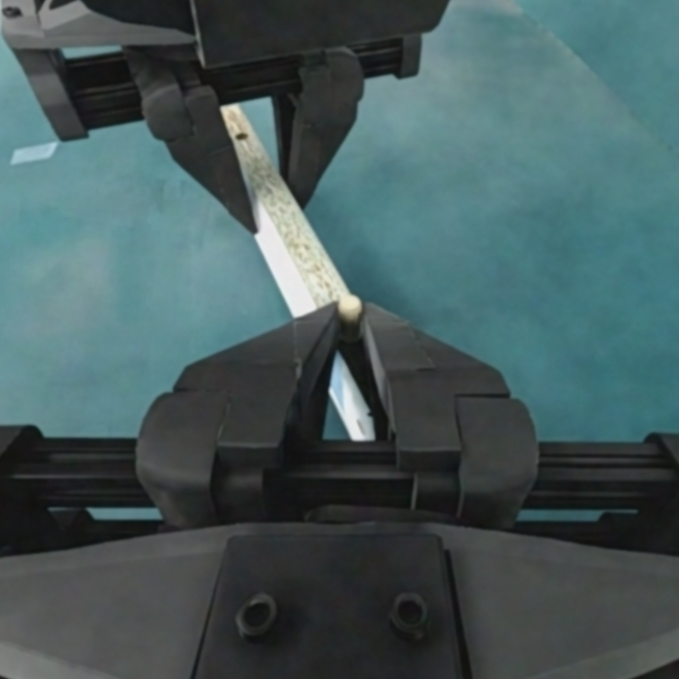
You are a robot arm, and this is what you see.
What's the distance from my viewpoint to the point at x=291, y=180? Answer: It's roughly 230 millimetres from the lens.
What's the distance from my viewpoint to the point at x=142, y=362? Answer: It's roughly 233 millimetres from the lens.
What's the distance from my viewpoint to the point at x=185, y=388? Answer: It's roughly 92 millimetres from the lens.
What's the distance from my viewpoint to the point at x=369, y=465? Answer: It's roughly 88 millimetres from the lens.
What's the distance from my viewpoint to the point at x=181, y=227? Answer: It's roughly 294 millimetres from the lens.
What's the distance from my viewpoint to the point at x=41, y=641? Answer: It's roughly 57 millimetres from the lens.
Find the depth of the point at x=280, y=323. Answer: Estimated at 245 millimetres.
